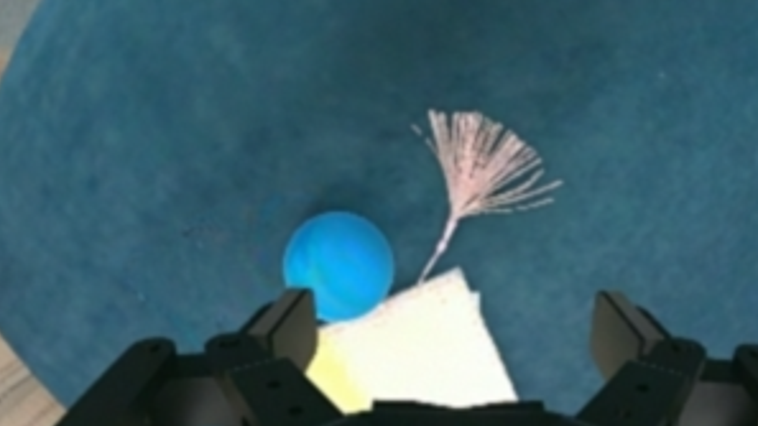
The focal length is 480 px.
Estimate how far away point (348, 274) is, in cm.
24.4
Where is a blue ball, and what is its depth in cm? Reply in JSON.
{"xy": [345, 256], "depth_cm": 24.4}
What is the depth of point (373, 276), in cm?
25.2
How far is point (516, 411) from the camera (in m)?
0.079
